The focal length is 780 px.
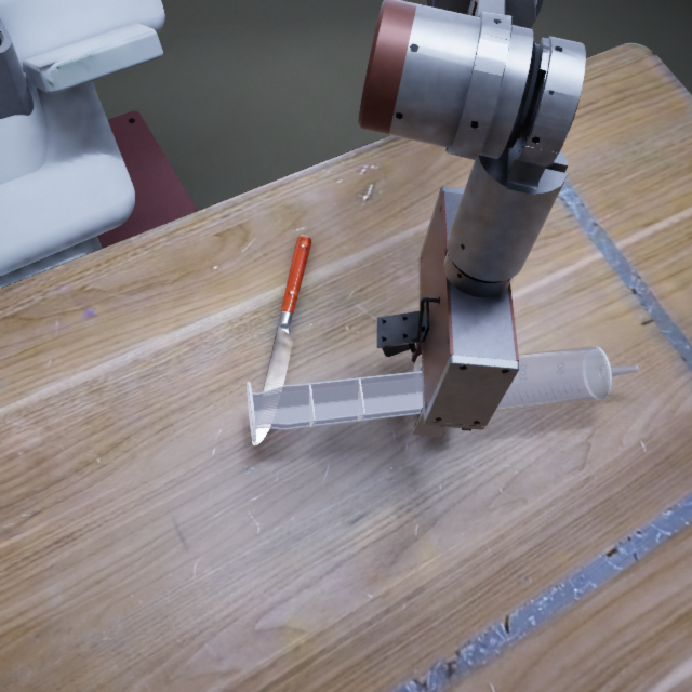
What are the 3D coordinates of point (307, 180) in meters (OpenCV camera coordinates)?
(-0.039, -0.168, 0.791)

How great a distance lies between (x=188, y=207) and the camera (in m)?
1.416

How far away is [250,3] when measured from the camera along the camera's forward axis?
6.770 feet

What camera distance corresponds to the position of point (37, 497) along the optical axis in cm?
63.3

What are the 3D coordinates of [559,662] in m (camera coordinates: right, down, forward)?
(0.170, 0.252, 0.624)

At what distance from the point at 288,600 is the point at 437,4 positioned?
0.445 m

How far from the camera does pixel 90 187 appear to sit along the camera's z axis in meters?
0.969

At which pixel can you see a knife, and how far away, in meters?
[285,315], 0.715 meters

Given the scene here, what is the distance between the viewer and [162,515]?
2.093ft

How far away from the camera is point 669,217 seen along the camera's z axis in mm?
821

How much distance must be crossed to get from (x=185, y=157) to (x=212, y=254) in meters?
1.178

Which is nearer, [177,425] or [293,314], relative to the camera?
[177,425]

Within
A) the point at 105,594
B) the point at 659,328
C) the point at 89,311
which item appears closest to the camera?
the point at 105,594

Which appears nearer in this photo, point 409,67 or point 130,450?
point 409,67

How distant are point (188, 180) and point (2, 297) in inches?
45.79

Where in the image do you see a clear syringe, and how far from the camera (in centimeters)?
(306, 408), 63.8 centimeters

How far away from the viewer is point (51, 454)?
0.649 m

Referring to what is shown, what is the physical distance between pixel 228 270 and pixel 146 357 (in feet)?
0.373

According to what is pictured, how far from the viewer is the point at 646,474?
69.9 centimetres
